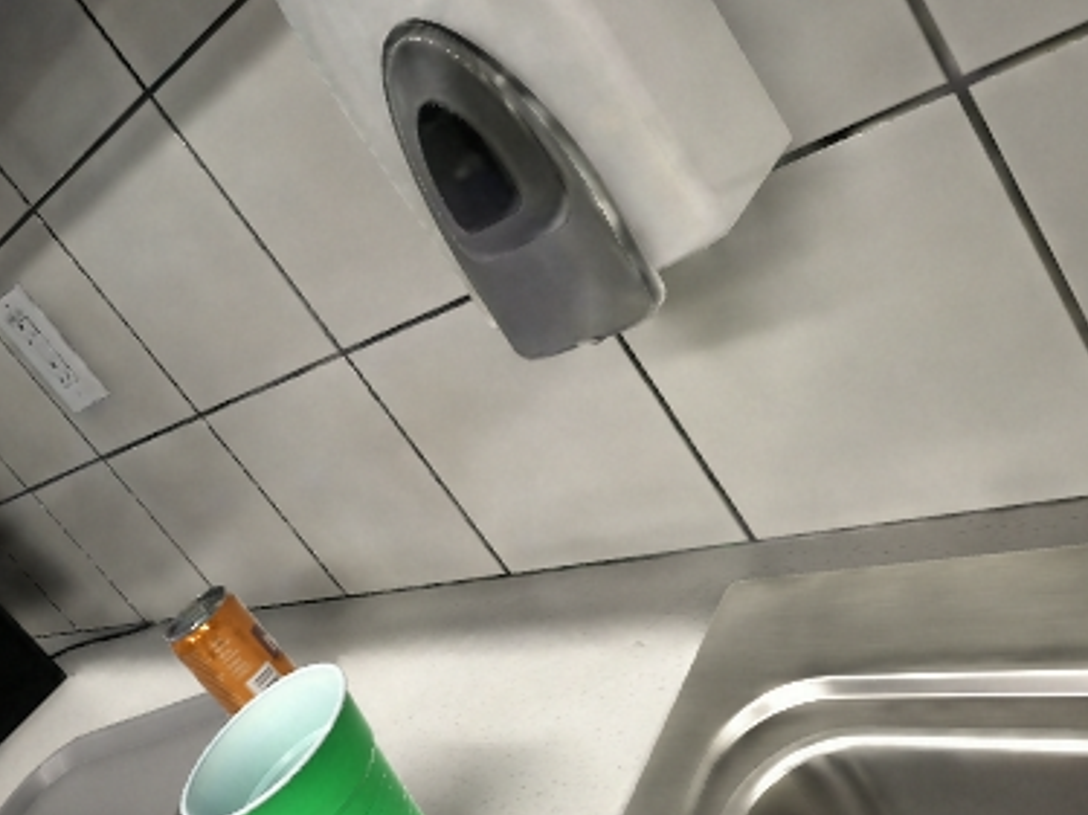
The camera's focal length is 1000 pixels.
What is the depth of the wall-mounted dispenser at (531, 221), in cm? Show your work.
Actual size ≈ 14.1 cm
Edge pixels: (408, 17), (603, 341)
Apparent size = √((603 − 408)² + (341 − 17)²) = 378 px
Depth = focal length × actual size ÷ apparent size = 1000 × 14.1 ÷ 378 = 37.3 cm
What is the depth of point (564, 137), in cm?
35.9
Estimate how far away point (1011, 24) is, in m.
0.35
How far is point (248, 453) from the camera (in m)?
0.80
